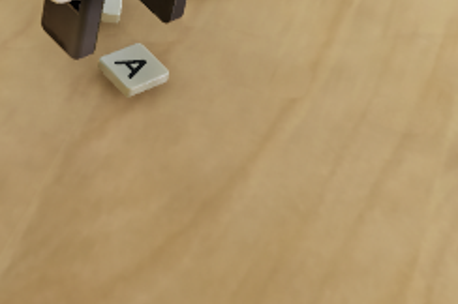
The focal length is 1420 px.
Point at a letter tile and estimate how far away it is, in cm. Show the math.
Position in the image: (139, 62)
Endpoints: (114, 51), (151, 88)
Size in the image = sqrt((151 - 114)^2 + (88 - 51)^2) = 52 px
True size ≈ 1.9 cm
Distance from the camera = focal length * true size / size in the image = 1420 * 1.9 / 52 = 51.9 cm
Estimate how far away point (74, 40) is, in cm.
46.3
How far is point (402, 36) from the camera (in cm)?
54.5
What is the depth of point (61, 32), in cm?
46.8
